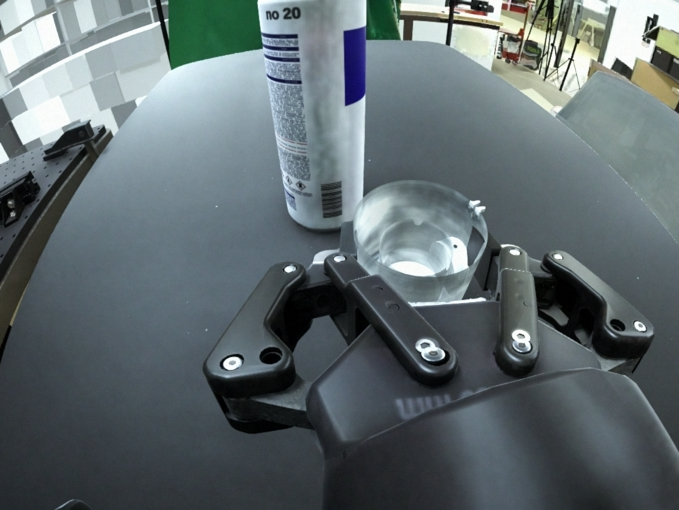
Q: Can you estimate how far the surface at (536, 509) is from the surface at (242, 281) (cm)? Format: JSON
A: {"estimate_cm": 21.1}
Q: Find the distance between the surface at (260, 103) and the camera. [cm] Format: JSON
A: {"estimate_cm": 41.3}
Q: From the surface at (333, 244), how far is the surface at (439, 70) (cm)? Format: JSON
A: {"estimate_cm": 47.3}
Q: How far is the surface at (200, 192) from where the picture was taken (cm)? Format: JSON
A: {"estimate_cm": 28.3}
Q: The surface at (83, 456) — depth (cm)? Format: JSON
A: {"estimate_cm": 12.8}
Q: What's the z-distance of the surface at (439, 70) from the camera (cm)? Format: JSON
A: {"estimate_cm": 51.5}
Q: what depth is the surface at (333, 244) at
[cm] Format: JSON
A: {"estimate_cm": 23.6}
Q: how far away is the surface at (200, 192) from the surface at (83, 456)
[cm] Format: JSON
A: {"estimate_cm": 23.9}
